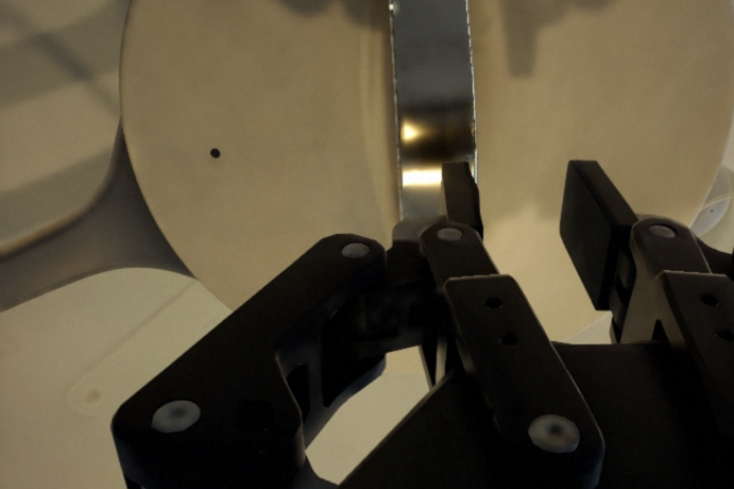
(1) I need to center on point <411, 207>. Shift left or right? Tell me briefly.
Solution: Left!
(2) I need to center on point <9, 24>. Shift left or right? Tell me briefly.
Solution: Left!
(3) What is the projected distance from the fingertips to point <9, 24> along the approach direction, in cm? Tell me briefly.
Solution: About 17.6 centimetres, forward only.
(4) Give the depth of point <411, 207> relative to the camera. In cm, please. Tell me briefly.
Solution: I'd estimate 20.3 centimetres.
